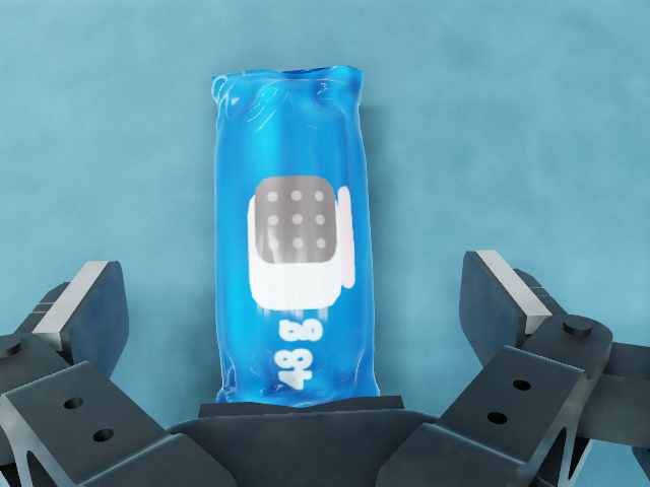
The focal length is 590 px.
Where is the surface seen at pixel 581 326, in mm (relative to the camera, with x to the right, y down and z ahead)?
(46, 15, 106)

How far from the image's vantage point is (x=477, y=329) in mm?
141

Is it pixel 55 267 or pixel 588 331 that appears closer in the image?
pixel 588 331

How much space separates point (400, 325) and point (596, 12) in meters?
0.129

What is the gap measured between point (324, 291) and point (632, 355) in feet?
0.223

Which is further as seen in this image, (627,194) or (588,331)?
(627,194)

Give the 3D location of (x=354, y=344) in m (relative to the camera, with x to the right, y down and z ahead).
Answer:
(0.008, 0.026, 0.151)

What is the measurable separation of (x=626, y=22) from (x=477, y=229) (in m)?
0.092

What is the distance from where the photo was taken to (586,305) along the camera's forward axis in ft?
0.626

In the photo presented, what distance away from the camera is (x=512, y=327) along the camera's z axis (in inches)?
4.66

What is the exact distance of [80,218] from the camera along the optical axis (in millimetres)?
186

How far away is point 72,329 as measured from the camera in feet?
0.368

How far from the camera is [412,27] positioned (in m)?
0.202

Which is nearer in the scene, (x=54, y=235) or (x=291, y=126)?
(x=291, y=126)

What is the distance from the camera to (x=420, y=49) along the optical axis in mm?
201

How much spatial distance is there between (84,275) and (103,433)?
0.215 ft

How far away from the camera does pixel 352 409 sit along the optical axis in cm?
9.0

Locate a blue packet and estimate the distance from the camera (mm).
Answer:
[266,171], 149 mm
